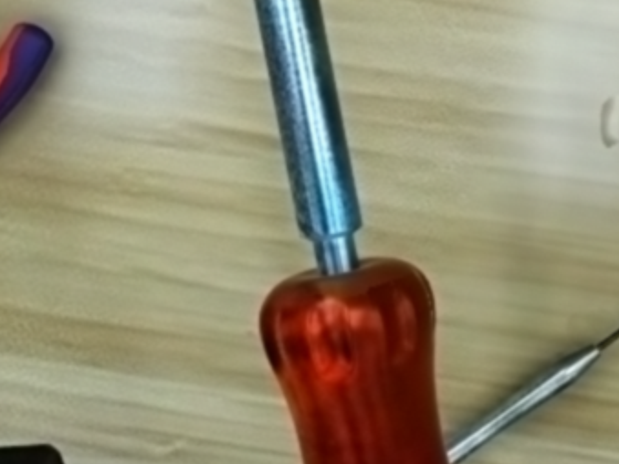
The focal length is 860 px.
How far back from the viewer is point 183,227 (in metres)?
0.26

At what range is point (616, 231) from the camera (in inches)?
9.50

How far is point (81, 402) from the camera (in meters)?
0.27

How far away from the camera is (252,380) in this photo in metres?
0.26

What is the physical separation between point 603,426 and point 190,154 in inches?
5.66

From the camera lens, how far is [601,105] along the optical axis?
240mm

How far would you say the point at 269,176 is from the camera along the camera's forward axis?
25.6 cm

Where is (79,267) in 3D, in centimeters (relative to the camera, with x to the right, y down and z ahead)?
(-6.7, 1.0, 26.6)

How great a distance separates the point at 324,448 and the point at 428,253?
12.3cm

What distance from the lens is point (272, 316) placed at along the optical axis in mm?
135

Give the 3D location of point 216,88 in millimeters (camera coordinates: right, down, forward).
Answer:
(-27, -43, 257)

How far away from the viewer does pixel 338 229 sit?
0.14 m

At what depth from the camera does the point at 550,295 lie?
0.24m

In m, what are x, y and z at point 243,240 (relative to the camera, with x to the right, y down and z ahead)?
(-0.019, 0.002, 0.258)

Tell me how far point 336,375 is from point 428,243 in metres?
0.13
